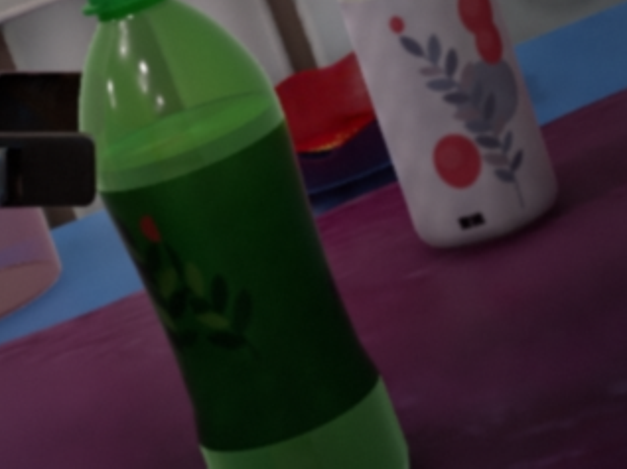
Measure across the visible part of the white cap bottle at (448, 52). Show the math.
Actual span ≈ 6.4 cm
Edge pixels: (364, 81), (508, 33)
Apparent span = √((508 − 364)² + (81 − 33)²) = 152 px
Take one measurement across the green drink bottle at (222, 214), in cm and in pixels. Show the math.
Actual span ≈ 6.0 cm
Edge pixels: (126, 250), (303, 185)
Apparent span = √((303 − 126)² + (250 − 185)²) = 189 px
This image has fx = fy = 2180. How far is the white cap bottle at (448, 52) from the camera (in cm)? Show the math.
Distance = focal length × actual span / apparent span = 2180 × 6.4 / 152 = 91.8 cm
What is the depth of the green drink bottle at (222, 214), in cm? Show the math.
Distance = focal length × actual span / apparent span = 2180 × 6.0 / 189 = 69.2 cm
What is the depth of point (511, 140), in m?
0.92
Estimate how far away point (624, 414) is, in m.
0.71
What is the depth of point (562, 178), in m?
0.98
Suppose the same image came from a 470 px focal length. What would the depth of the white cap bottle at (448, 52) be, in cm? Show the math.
Distance = focal length × actual span / apparent span = 470 × 6.4 / 152 = 19.8 cm
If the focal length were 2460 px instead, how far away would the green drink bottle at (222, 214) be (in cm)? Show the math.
Distance = focal length × actual span / apparent span = 2460 × 6.0 / 189 = 78.1 cm
